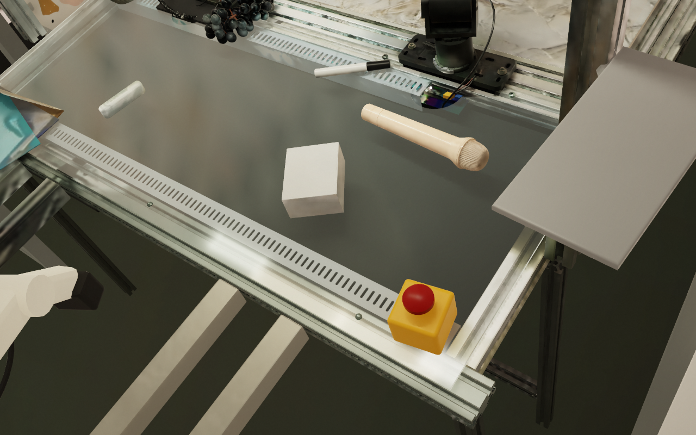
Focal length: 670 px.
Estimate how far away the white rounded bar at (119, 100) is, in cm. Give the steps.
Actual span ≈ 9.4 cm
Edges: (101, 114), (142, 85)
Span in the image = sqrt((142 - 101)^2 + (114 - 85)^2) = 50 px
Distance = focal length * actual span / span in the image = 670 * 9.4 / 50 = 126.0 cm
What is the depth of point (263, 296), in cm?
97.5
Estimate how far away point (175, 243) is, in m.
1.068
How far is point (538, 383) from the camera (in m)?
1.354
